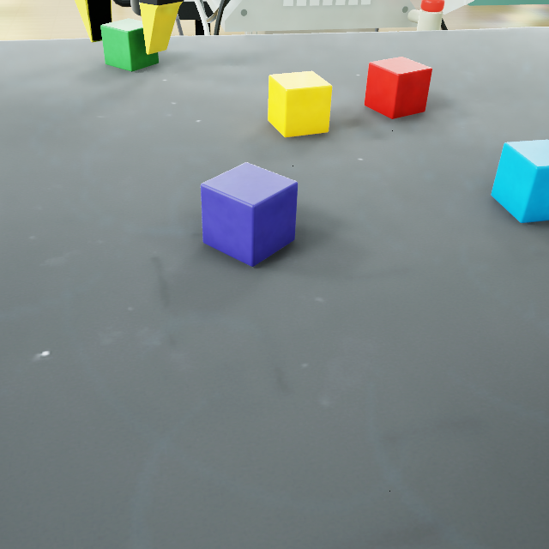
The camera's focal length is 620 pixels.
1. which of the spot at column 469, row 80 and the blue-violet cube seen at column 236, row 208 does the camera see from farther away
spot at column 469, row 80
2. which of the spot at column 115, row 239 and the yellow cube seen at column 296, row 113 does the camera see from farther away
yellow cube seen at column 296, row 113
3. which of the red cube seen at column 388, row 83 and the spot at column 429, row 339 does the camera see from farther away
red cube seen at column 388, row 83
